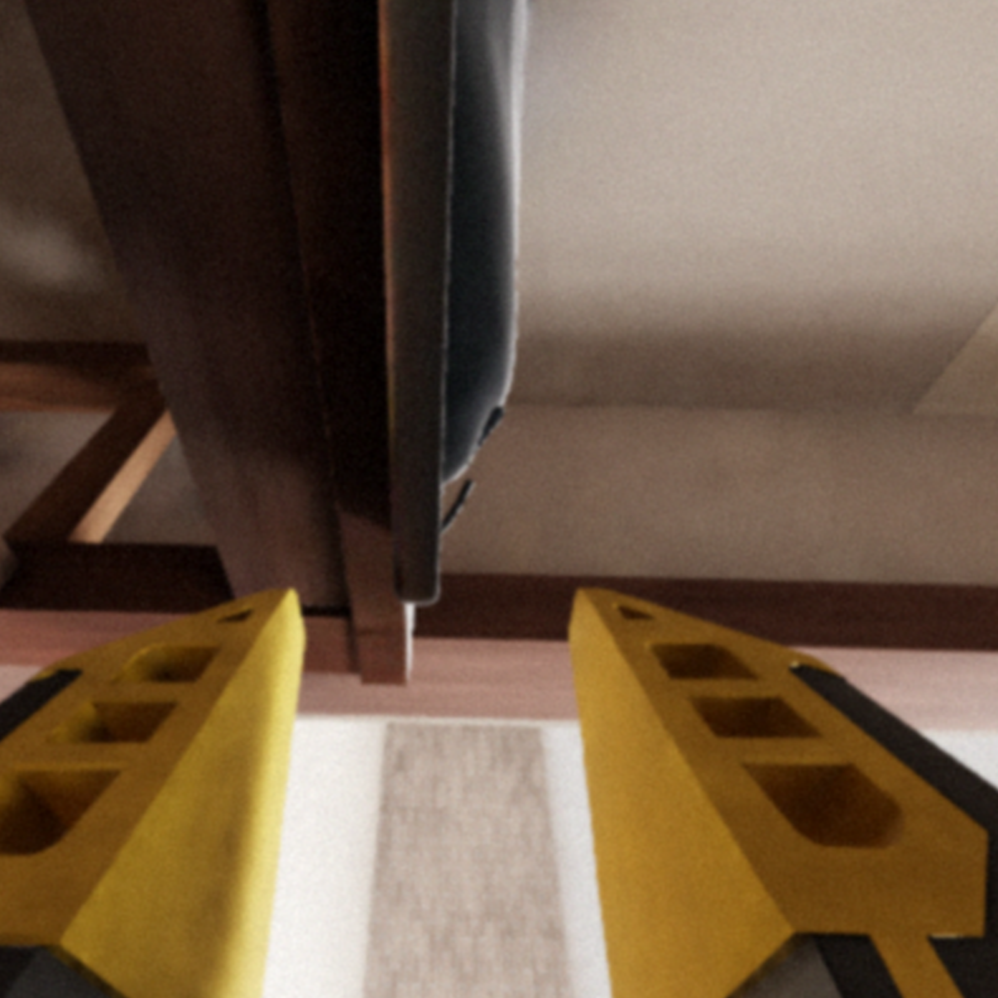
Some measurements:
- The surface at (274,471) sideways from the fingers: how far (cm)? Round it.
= left: 6
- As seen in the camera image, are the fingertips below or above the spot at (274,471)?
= below
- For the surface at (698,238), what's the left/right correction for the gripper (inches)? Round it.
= right: 8
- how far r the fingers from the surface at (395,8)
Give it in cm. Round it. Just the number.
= 10
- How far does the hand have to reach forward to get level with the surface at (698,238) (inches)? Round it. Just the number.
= 15
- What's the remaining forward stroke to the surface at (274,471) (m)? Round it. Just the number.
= 0.08
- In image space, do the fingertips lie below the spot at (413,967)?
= no
